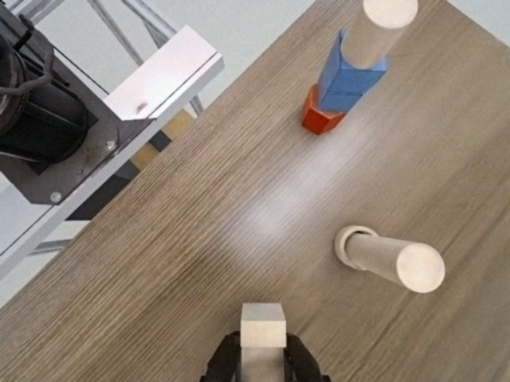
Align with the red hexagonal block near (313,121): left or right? Right
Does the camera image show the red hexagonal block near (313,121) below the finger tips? No
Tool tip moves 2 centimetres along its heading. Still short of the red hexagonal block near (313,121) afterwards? Yes
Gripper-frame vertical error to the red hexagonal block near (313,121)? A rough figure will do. 19 centimetres up
